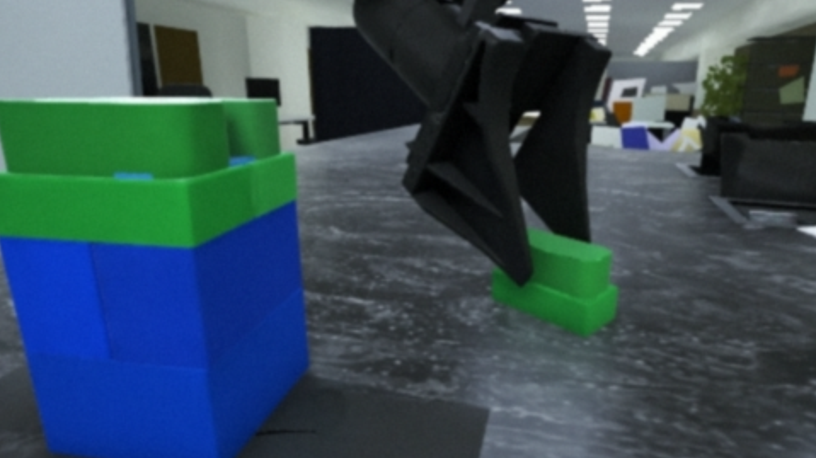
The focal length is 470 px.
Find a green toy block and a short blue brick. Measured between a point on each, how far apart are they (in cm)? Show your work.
Green toy block: pixel (65, 177), depth: about 13.0 cm
Short blue brick: pixel (183, 286), depth: about 13.4 cm
Difference in the image plane: about 4.3 cm
Depth difference = 13.4 - 13.0 = 0.4 cm
Distance = sqrt(difference in the image plane^2 + depth difference^2) = sqrt(4.3^2 + 0.4^2) = 4.3 cm
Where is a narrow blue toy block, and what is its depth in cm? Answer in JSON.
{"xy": [48, 317], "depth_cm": 14.3}
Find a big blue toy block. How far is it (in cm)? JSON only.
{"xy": [195, 440], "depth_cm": 14.7}
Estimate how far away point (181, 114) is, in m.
0.13
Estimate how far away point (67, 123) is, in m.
0.13
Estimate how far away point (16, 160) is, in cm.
13.3
